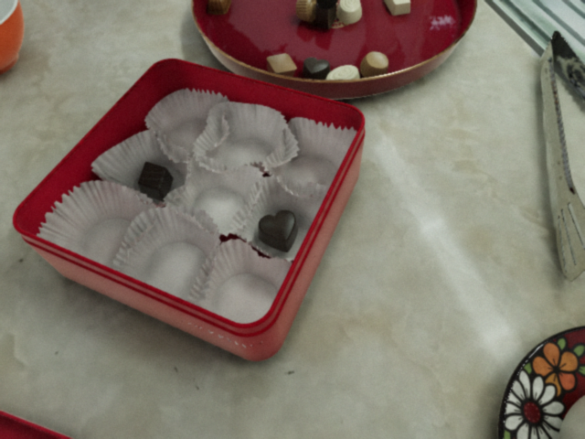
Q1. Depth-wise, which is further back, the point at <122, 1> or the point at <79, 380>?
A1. point at <122, 1>

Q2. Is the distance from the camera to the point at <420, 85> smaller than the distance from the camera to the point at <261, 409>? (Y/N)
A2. N.

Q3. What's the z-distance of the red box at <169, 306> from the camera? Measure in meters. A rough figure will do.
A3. 0.24

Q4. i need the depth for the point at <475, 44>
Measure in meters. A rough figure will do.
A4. 0.44

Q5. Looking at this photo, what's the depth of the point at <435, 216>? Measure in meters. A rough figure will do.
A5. 0.33

